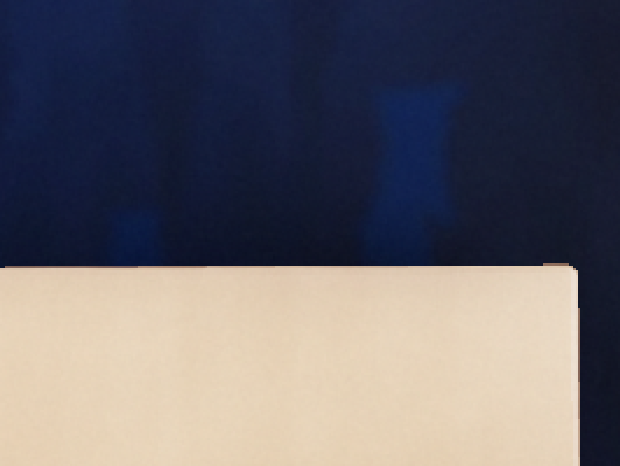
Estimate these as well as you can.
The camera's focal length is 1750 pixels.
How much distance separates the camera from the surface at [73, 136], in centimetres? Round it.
23 cm
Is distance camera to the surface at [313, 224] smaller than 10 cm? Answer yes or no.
No
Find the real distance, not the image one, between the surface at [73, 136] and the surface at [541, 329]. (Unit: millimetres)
82 mm
